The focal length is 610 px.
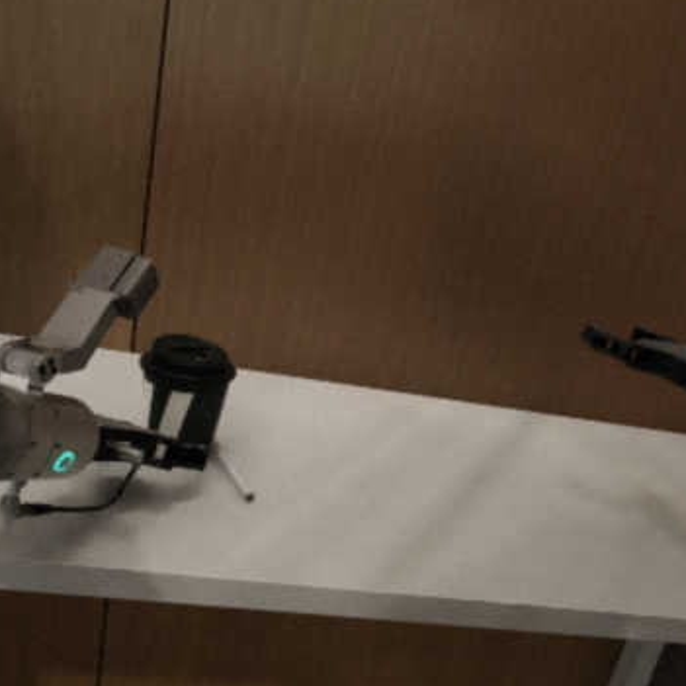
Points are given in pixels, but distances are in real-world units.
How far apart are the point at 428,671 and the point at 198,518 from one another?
815 mm

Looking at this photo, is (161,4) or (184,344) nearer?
(184,344)

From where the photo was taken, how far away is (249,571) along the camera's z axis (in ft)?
1.41

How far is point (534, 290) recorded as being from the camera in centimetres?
93.4

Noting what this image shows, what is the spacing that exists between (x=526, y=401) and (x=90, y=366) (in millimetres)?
654

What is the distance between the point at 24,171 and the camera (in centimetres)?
79.1

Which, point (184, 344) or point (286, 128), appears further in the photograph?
point (286, 128)

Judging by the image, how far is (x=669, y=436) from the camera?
100.1 cm

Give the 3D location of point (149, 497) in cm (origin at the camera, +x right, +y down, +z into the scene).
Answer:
(-16.3, 13.1, 49.9)

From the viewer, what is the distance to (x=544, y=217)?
35.73 inches

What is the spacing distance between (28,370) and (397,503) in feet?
1.17

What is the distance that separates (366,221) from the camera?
0.87m

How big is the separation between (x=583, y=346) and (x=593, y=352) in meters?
0.02

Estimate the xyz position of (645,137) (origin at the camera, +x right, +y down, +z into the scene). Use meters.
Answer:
(0.430, -0.288, 0.900)

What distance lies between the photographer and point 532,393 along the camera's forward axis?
38.49 inches

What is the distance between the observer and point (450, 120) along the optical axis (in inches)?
33.62
